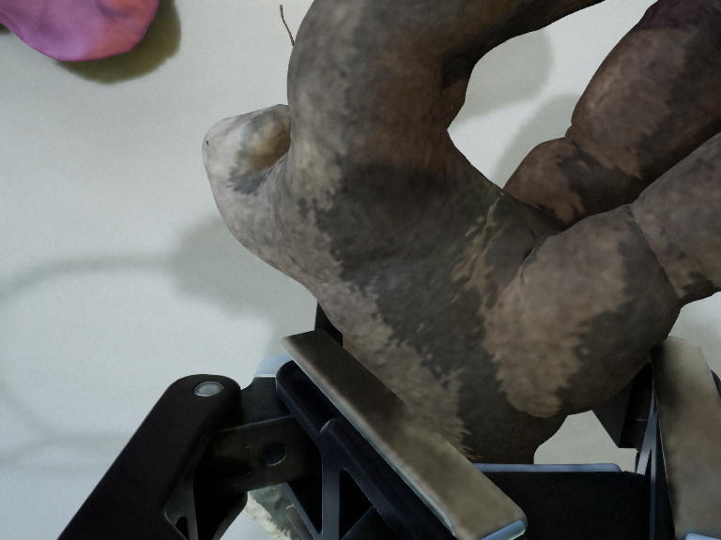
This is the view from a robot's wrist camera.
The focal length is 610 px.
Query: The spot at pixel (131,7) to the spot at pixel (535,340), how far (cm)?
Result: about 17.0cm
Query: The spot at pixel (181,121) to the spot at pixel (277,502), how far (cm)?
Result: about 17.6cm
Query: The spot at pixel (320,148) to the spot at pixel (429,517), how far (cm)?
Result: about 7.1cm
Query: i need the depth for the spot at pixel (131,7)
Answer in cm.
Result: about 20.1cm
Query: depth of the spot at pixel (429,517)
Answer in cm.
Result: about 7.8cm
